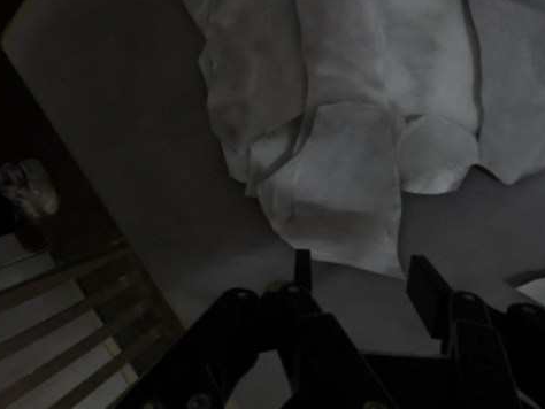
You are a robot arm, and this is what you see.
- Gripper-to-point (127, 16) alignment offset, please. No need to be exact.
- left 18 cm, then up 16 cm
- Should the hand be moved left or right to match up with point (246, 220)?
- left
- Verify: TCP axis passes within 4 cm of the crumpled tissue at pixel (357, 201).
- yes
- gripper pushed 3.4 cm where it points... still short of the crumpled tissue at pixel (357, 201)?
- yes
